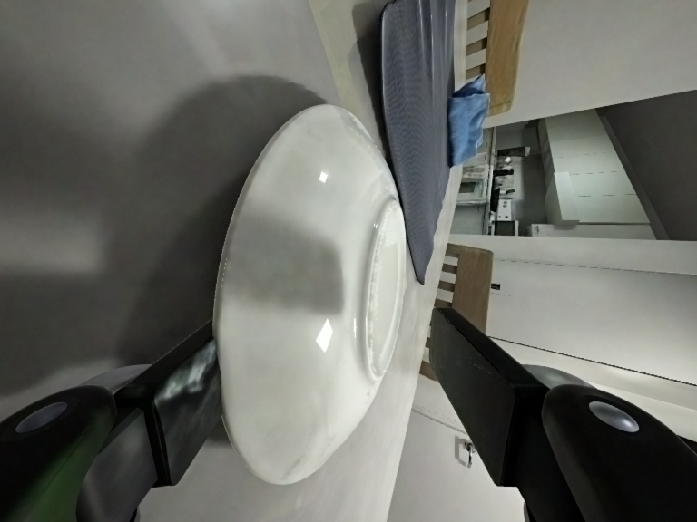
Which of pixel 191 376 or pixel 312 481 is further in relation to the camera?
pixel 312 481

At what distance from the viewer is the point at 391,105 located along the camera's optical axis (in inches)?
7.49

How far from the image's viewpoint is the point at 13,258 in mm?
45

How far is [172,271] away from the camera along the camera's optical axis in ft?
0.225

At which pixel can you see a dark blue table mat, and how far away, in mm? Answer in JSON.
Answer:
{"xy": [411, 73], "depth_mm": 232}

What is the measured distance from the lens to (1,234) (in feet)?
0.142

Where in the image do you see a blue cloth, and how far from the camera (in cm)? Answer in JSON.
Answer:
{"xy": [461, 136], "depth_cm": 45.0}

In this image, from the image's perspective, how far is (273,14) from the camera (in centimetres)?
9.0

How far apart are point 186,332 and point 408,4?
32.0 cm

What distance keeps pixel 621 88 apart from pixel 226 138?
75.31 inches

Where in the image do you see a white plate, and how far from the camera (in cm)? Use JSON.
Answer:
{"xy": [325, 288], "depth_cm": 7.1}

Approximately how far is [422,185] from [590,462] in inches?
13.26

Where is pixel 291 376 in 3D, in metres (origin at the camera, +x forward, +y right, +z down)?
(0.066, -0.017, 0.035)

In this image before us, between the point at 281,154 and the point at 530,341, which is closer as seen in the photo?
the point at 281,154

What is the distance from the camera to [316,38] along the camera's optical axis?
0.367ft

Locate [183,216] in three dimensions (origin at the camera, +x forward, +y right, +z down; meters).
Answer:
(0.070, -0.053, -0.015)

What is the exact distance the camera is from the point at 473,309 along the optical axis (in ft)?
1.999

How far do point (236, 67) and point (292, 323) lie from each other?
9.4 centimetres

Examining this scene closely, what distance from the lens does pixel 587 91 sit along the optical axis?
1.129 metres

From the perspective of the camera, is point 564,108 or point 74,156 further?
point 564,108
